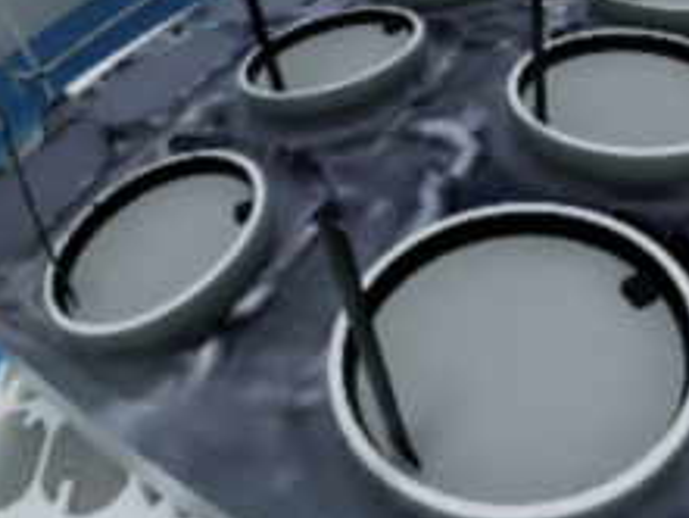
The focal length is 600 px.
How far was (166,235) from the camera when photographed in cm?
11.2

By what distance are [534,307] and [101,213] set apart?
9.1 centimetres

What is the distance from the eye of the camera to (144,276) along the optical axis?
0.346 feet

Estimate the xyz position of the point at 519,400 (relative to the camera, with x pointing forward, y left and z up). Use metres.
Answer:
(0.068, -0.021, -0.017)

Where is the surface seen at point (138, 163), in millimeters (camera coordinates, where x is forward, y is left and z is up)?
(142, 51, 24)

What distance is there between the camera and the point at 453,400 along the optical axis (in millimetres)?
70

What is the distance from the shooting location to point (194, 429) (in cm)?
8.1

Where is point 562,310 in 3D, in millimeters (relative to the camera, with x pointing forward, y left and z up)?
(75, -29, -7)

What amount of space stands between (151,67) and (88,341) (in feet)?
0.441

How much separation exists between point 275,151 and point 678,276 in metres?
0.085

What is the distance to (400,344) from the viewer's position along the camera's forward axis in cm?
7.9

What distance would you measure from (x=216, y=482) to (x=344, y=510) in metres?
0.017

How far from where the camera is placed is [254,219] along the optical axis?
100 millimetres

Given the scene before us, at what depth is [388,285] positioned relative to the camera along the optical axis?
0.277ft

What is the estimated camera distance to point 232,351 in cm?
8.9

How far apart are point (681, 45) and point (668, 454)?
9.3 centimetres

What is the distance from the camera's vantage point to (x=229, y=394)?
83mm

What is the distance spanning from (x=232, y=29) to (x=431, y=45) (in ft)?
0.262
